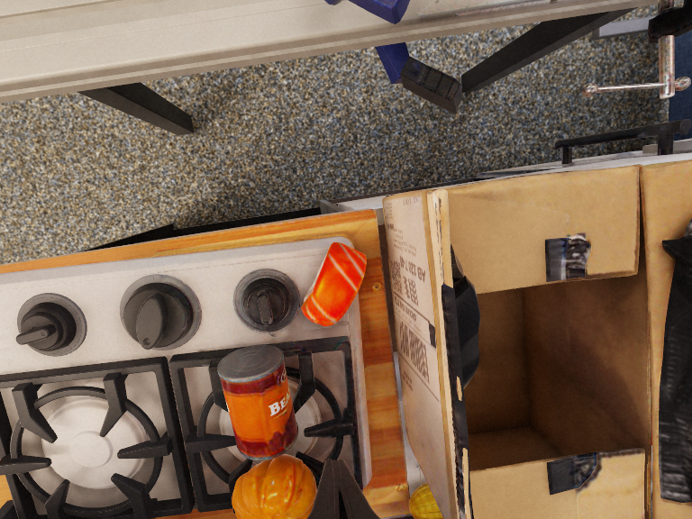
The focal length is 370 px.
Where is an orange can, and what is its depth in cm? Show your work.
Position in the image: (255, 420)
Edge pixels: (246, 347), (274, 458)
Size in pixels = √((274 - 246)² + (458 - 347)²) = 114 px
True size ≈ 7.6 cm
Depth = focal length × true size / size in pixels = 370 × 7.6 / 114 = 24.7 cm
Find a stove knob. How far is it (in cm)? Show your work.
Position in the image: (166, 322)
Edge pixels: (134, 339), (181, 291)
Size in pixels = √((181 - 134)² + (339 - 291)²) = 67 px
True size ≈ 4.9 cm
Depth = focal length × true size / size in pixels = 370 × 4.9 / 67 = 27.1 cm
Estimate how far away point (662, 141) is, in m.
0.434
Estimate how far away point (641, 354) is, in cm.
20.1
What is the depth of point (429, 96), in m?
0.305
